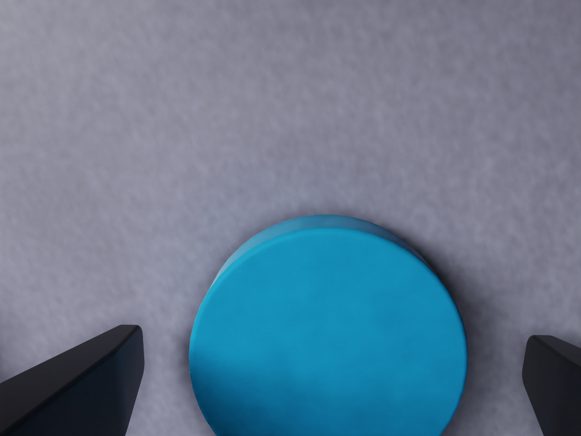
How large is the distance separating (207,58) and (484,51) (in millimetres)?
54

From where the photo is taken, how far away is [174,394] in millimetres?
121

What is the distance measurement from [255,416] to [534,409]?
53 mm

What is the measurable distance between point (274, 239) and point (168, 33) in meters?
0.046

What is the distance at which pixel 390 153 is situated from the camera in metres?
0.109

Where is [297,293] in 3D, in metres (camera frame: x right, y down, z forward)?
(0.001, 0.014, 0.099)

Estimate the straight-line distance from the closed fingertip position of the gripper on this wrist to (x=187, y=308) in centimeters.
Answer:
3.3

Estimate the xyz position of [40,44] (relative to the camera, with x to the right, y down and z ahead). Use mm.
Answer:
(-50, -35, 107)

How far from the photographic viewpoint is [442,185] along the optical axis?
11.0cm

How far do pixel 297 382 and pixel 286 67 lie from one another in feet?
0.202

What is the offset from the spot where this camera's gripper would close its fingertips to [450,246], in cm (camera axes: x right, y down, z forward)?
(2.5, -2.2, 0.5)

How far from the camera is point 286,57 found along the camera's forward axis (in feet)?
0.348

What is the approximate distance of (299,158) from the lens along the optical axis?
11.0 cm

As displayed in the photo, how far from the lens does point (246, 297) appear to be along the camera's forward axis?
3.92 inches

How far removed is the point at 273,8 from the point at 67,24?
4.1 cm

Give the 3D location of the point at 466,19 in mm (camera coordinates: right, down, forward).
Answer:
(34, -39, 104)

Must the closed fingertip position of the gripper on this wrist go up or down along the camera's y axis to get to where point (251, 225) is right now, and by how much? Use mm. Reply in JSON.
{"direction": "up", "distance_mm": 26}

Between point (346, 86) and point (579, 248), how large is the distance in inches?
2.33

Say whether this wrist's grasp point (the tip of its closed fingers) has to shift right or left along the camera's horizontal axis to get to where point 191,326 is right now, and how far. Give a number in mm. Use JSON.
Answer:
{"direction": "left", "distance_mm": 30}

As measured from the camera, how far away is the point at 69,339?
0.389 feet

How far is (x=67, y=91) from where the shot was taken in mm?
108

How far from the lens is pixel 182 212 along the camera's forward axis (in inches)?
4.43
